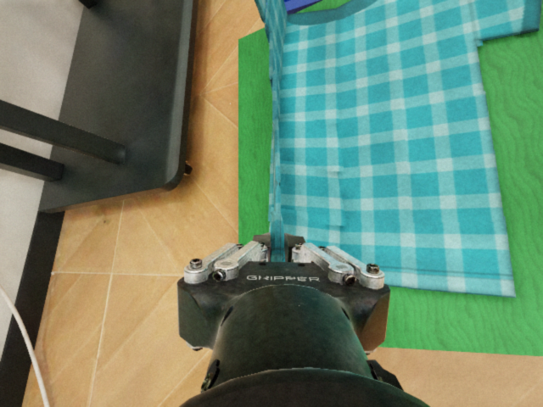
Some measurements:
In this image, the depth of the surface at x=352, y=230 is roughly 30.9 cm.
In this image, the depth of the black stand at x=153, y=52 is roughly 58.4 cm.
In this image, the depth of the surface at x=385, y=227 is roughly 29.5 cm.
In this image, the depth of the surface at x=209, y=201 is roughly 53.3 cm.
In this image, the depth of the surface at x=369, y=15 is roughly 36.8 cm.
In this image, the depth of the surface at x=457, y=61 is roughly 30.4 cm.
